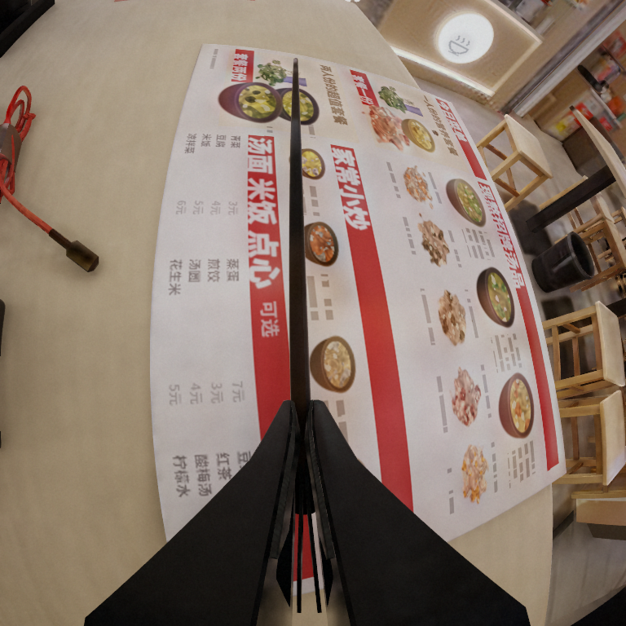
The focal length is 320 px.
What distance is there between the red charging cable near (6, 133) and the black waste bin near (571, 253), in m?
I'd say 1.856 metres.

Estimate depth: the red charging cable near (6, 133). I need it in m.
Somewhere near 0.115 metres.

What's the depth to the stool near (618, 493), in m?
I'd estimate 0.871 metres.

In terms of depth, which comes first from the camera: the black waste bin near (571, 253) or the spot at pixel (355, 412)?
The spot at pixel (355, 412) is closest.

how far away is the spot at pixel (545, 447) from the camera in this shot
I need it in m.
It's 0.193 metres away.

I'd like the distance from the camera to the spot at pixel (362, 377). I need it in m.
The camera is 0.165 metres from the spot at pixel (362, 377).

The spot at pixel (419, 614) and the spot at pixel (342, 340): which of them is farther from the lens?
The spot at pixel (342, 340), by depth.

